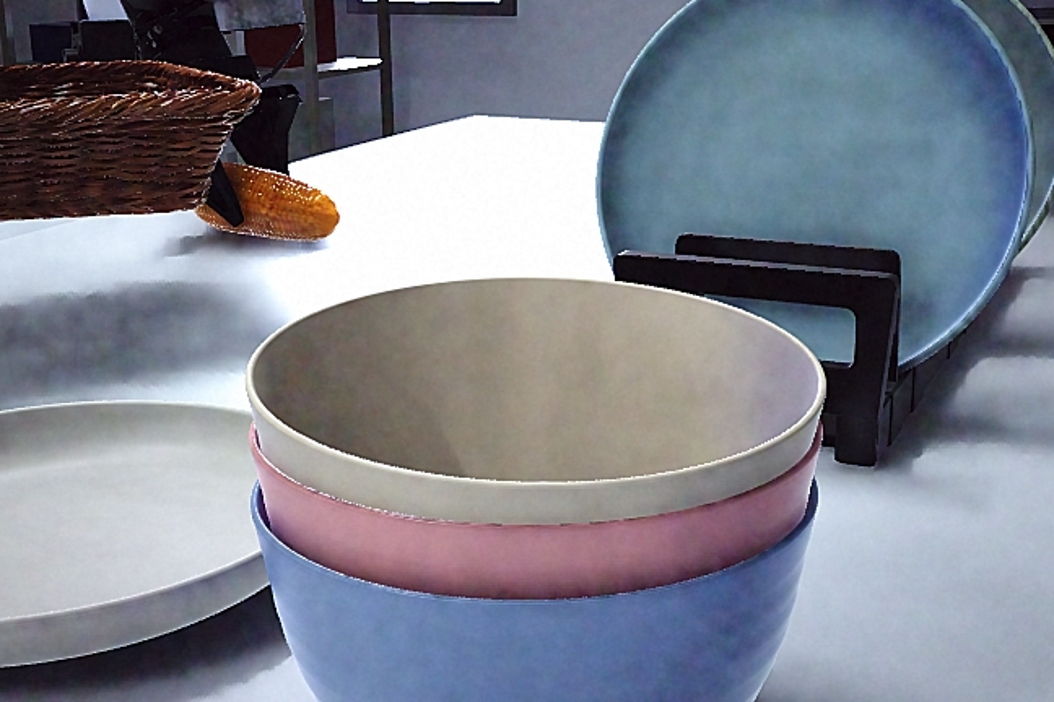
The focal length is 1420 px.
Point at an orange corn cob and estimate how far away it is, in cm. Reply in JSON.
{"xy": [296, 205], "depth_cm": 97.0}
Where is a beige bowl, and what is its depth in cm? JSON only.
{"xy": [335, 403], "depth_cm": 39.1}
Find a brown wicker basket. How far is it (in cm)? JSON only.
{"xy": [166, 117], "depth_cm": 71.5}
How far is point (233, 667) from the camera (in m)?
0.42
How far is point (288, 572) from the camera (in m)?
0.32
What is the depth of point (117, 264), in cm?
93.3
